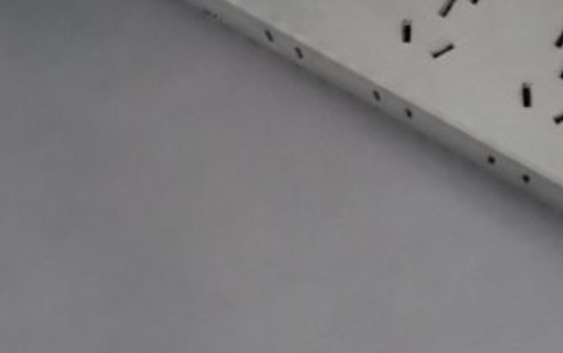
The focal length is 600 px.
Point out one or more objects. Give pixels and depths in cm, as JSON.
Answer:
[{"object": "white power strip", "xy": [492, 5], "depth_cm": 18.5}]

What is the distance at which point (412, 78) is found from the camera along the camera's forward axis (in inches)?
7.36

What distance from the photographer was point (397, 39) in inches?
7.52

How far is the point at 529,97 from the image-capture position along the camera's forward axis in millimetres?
178

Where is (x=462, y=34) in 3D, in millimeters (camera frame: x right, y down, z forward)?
(58, -46, 186)

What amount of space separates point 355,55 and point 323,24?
0.02 metres

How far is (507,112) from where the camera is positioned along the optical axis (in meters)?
0.18

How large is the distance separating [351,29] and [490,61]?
4.7 cm

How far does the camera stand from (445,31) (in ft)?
0.61

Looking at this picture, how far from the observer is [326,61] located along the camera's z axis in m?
0.20

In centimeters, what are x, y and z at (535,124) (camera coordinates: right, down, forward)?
(7.7, -1.6, 17.3)

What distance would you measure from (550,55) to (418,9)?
4.6cm

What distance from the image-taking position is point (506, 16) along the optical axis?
0.602ft

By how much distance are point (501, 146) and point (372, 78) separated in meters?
0.05

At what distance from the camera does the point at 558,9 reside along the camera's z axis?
7.06 inches
